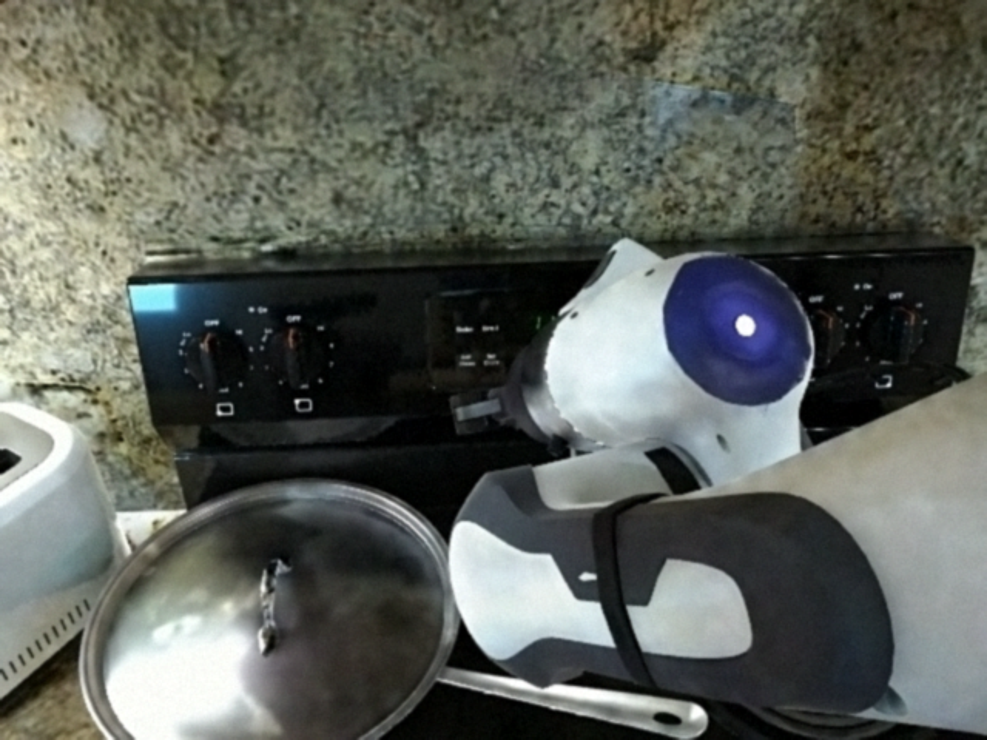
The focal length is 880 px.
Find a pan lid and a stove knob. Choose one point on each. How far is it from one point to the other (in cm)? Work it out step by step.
Pan lid: at (224, 600), depth ≈ 75.8 cm
Stove knob: at (299, 364), depth ≈ 77.7 cm
Offset across the image ≈ 21.1 cm
Depth offset = 77.7 - 75.8 = 1.9 cm
Distance = √(offset across the image² + depth offset²) = √(21.1² + 1.9²) = 21.2 cm
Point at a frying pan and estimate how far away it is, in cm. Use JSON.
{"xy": [602, 708], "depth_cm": 63.9}
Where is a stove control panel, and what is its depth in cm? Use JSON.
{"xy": [517, 307], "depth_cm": 79.2}
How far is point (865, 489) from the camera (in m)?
0.228
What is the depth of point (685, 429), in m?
0.398
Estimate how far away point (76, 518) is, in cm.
81.8
